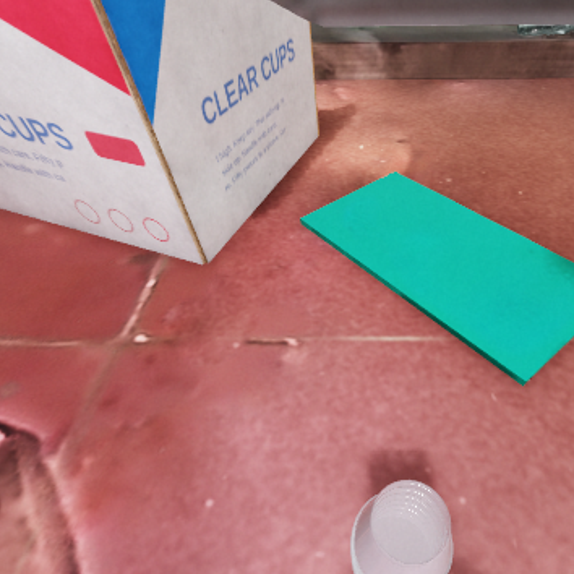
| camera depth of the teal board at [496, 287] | 26.9 centimeters |
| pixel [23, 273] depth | 37.2 centimeters |
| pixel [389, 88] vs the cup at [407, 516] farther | pixel [389, 88] |
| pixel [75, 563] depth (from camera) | 19.3 centimeters |
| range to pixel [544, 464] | 17.7 centimeters |
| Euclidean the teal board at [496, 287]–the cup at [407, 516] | 21.4 centimeters |
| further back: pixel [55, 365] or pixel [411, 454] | pixel [55, 365] |
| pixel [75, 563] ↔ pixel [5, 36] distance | 29.3 centimeters |
